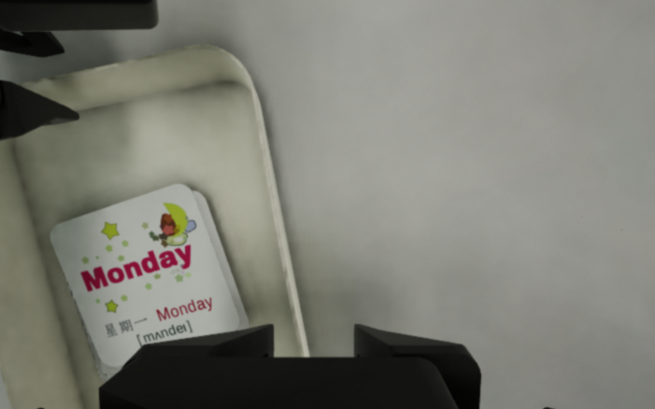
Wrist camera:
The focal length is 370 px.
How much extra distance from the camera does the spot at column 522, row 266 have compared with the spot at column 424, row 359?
Roughly 15.3 cm
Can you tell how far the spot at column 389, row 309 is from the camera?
Roughly 24.5 cm
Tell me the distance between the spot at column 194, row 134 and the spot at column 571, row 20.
Roughly 23.4 cm
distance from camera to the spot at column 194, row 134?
Roughly 23.4 cm
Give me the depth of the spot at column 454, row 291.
Roughly 24.0 cm
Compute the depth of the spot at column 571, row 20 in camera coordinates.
Roughly 21.4 cm
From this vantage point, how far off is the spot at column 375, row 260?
Roughly 24.1 cm
